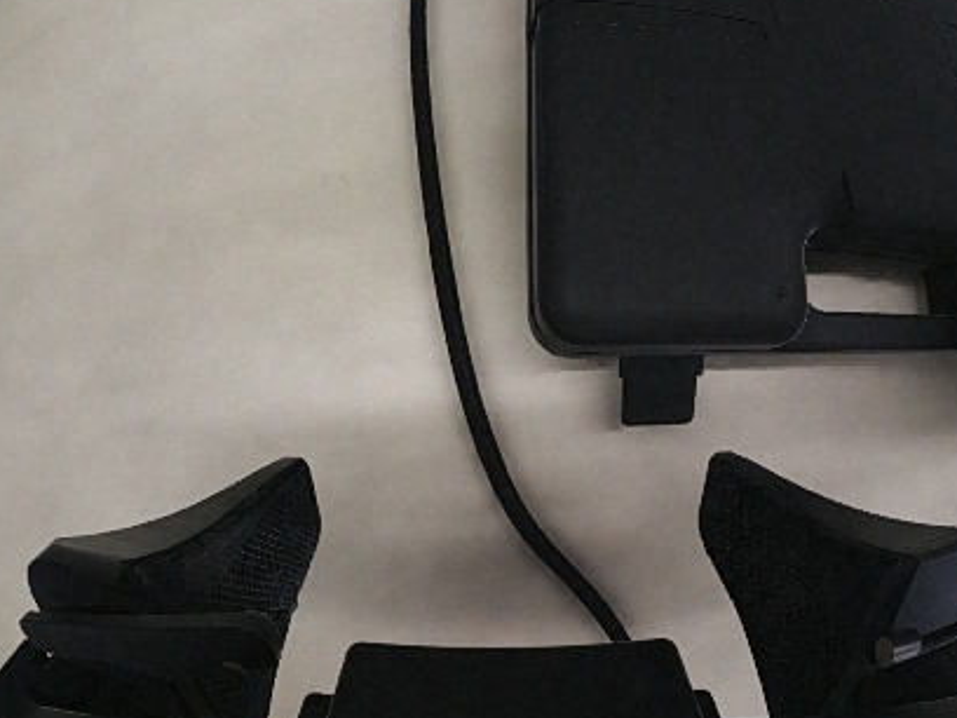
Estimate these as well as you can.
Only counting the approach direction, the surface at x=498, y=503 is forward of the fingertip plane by 5.8 cm.
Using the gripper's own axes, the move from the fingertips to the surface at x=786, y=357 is 11.4 cm to the right, 1.0 cm up and 7.5 cm forward.
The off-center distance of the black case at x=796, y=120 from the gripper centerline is 9.4 cm to the right.
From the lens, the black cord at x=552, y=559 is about 17.9 cm away.
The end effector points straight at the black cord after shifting 1.5 cm to the right and 5.5 cm down.
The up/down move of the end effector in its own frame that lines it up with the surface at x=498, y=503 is 3.9 cm down.
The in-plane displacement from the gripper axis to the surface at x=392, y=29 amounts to 5.2 cm to the left and 15.5 cm up.
